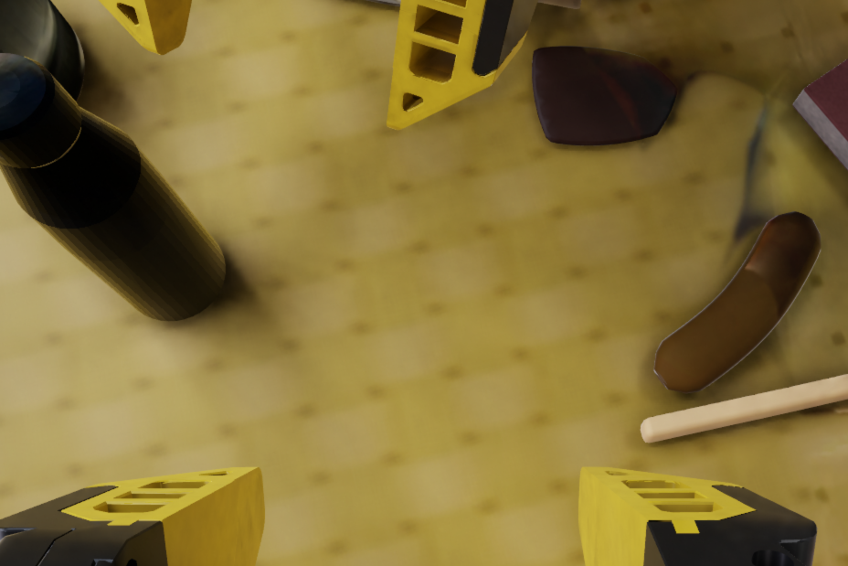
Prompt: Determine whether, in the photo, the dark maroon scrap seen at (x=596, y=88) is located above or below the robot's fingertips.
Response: above

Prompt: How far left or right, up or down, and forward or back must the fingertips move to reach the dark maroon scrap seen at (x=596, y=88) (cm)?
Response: right 5.6 cm, up 6.7 cm, forward 15.8 cm

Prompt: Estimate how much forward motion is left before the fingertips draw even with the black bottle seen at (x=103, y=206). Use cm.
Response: 5.3 cm

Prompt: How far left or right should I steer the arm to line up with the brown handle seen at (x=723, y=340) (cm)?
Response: right 9.1 cm

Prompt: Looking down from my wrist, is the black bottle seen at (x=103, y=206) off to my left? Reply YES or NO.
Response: YES

